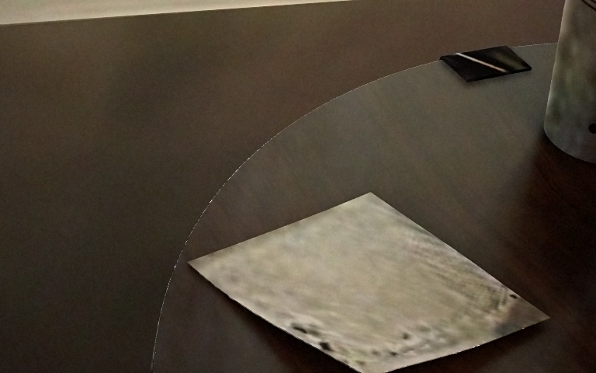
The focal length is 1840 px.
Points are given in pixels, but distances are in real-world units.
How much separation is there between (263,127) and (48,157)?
0.657 ft

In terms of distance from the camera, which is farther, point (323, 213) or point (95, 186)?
point (95, 186)

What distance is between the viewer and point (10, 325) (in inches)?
64.83

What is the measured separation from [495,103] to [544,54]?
78 millimetres

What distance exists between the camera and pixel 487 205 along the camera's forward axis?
100.4 cm

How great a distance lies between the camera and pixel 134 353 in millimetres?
1738

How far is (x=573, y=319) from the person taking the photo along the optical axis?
934 millimetres

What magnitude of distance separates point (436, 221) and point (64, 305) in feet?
2.429

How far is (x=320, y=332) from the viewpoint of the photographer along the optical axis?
0.874 metres

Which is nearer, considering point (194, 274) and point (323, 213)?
point (194, 274)

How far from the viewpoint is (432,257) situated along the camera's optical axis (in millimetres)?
950

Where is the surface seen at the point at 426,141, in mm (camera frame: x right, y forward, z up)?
(73, 1045, 26)

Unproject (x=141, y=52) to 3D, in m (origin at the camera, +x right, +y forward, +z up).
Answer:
(-0.130, 1.522, 0.111)

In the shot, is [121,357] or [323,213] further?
[121,357]

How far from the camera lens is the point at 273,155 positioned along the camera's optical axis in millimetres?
1005

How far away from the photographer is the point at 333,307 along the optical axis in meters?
0.901

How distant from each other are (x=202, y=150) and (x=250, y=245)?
2.261 ft
